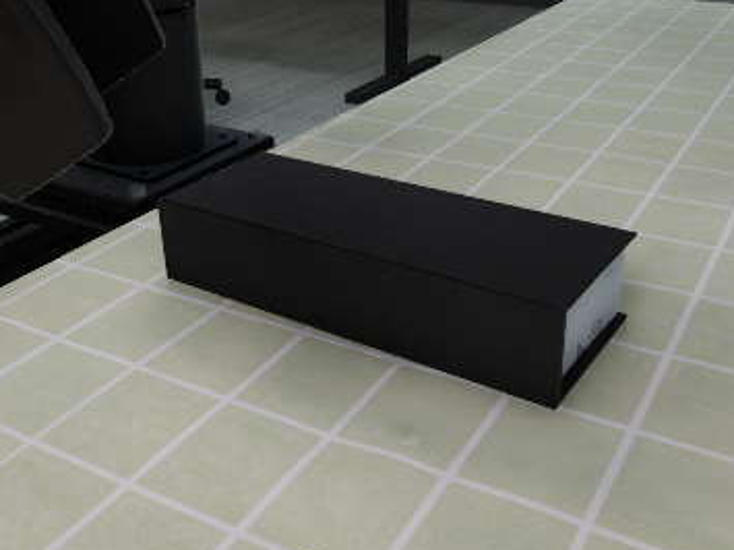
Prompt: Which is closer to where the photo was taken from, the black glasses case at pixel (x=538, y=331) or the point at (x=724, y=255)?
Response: the black glasses case at pixel (x=538, y=331)

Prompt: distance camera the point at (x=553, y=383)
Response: 27.7 cm

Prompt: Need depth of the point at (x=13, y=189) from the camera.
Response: 13.9 cm

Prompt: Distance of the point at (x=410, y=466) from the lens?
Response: 25.6 cm

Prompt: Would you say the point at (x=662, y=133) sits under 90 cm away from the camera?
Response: yes

